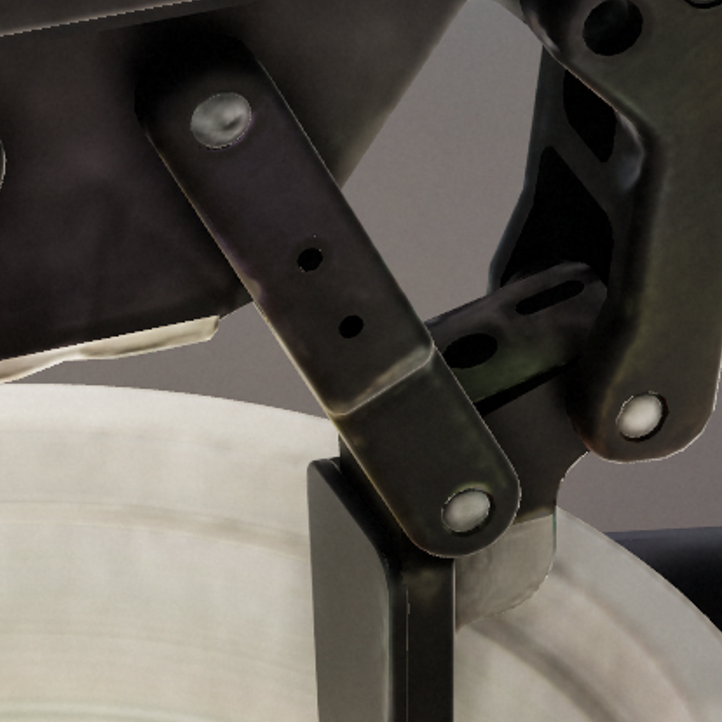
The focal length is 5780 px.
From where this photo was taken, how far away is the spot at 625,79?
A: 53cm
B: 133cm
C: 84cm
D: 211cm
=> A
From where this photo was taken, how far away is the spot at 154,513?
A: 62cm
B: 112cm
C: 202cm
D: 364cm
=> A
From where this photo was taken, how far away is the spot at 667,424?
A: 56cm
B: 81cm
C: 120cm
=> A
From where this photo was taken, how far away is the spot at 295,595?
A: 27cm
B: 62cm
C: 92cm
D: 41cm
=> B
From where this photo was taken, how far away is the spot at 77,616?
A: 62cm
B: 25cm
C: 40cm
=> A
From where this photo was taken, how far away is the spot at 239,518?
A: 62cm
B: 122cm
=> A
